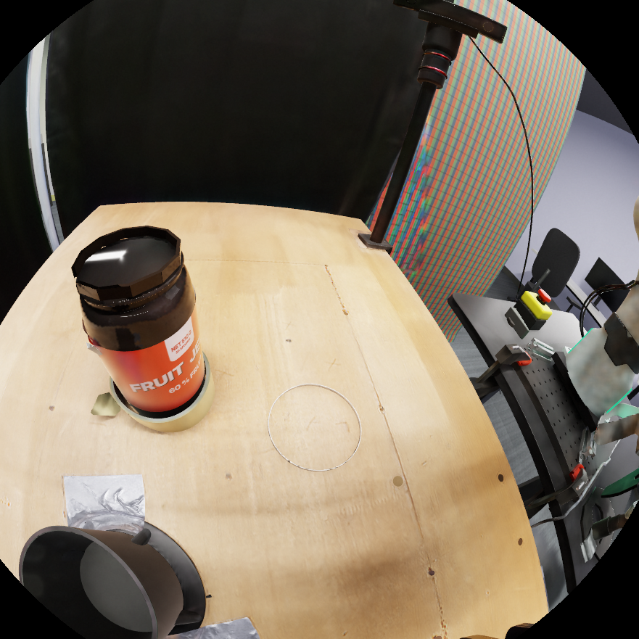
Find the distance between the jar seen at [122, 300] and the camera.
Roughly 90mm from the viewpoint.
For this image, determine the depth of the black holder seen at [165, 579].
The depth is 72mm.
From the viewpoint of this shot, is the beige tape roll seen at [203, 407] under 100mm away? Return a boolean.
False
